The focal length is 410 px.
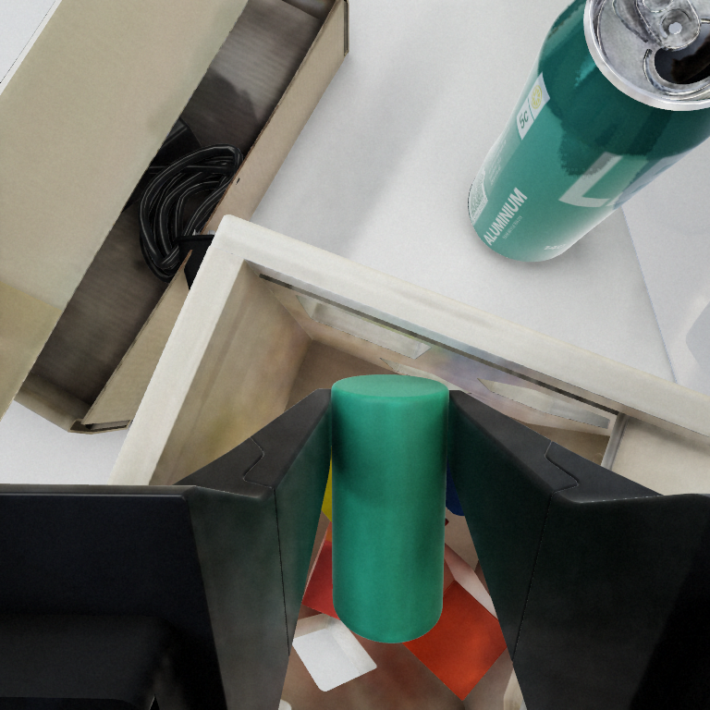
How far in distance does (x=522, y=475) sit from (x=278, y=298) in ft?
0.292

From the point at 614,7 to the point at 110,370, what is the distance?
0.813 feet

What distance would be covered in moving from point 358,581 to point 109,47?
17.2 centimetres

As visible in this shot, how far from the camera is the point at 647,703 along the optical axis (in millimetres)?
44

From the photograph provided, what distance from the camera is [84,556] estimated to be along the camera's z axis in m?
0.037

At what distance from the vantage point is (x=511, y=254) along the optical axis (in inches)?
8.66

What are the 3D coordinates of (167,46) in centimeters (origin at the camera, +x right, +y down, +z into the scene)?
(-6.1, -10.1, 13.3)

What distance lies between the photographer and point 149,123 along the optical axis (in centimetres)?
13.4

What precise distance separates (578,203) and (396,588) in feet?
0.501

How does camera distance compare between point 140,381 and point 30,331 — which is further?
point 140,381

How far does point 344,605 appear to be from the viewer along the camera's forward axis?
101 mm

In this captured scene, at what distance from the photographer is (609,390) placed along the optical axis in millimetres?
87

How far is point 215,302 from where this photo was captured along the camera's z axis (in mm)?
91

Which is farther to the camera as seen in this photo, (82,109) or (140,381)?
(140,381)

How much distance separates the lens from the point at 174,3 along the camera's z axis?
132 mm

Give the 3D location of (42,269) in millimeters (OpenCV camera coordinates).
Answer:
(-98, -27, 129)
